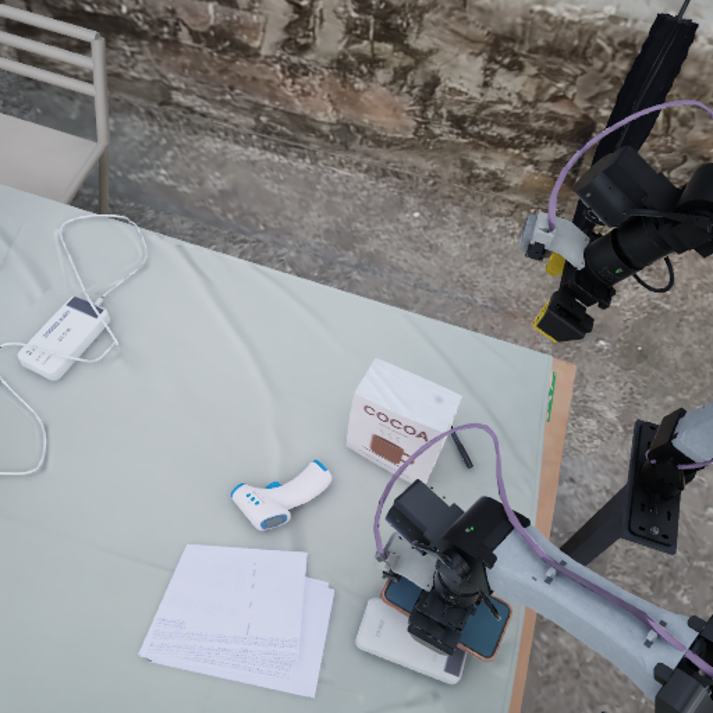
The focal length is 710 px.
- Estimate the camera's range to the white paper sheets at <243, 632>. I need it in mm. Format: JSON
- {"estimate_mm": 949}
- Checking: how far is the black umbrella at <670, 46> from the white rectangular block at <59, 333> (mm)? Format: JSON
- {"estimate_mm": 1320}
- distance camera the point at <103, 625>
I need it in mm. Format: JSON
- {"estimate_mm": 943}
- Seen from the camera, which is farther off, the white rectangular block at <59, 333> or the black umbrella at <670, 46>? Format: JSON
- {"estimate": "black umbrella"}
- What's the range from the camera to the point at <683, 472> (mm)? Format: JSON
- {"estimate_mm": 1005}
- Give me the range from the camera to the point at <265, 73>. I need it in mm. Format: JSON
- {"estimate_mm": 1869}
